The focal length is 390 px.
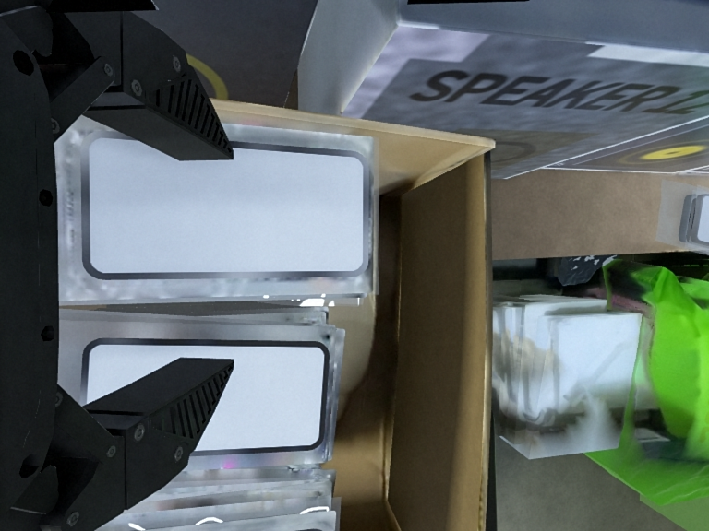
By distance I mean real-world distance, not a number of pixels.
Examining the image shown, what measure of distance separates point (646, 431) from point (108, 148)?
1174 mm

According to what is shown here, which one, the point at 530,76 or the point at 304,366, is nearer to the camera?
the point at 530,76

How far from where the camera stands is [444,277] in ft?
1.18

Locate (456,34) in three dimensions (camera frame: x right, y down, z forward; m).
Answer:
(0.045, -0.103, 0.176)

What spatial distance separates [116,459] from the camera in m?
0.11

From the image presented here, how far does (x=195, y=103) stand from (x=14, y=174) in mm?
99

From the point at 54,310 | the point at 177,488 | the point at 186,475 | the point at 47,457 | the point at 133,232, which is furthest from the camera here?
the point at 186,475

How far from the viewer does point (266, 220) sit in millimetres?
228

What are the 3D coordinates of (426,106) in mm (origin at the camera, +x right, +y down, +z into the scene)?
(48, -107, 265)

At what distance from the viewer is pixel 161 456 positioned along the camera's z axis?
131 millimetres

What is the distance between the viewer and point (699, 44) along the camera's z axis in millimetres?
202

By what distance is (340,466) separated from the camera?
453 mm

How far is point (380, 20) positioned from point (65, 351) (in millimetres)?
261

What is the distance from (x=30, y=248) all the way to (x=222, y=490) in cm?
26.2

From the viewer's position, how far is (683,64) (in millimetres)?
214

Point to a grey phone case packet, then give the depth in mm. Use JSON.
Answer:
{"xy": [672, 218], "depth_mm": 637}

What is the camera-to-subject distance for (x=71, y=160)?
0.20 meters

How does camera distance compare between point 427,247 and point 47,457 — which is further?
point 427,247
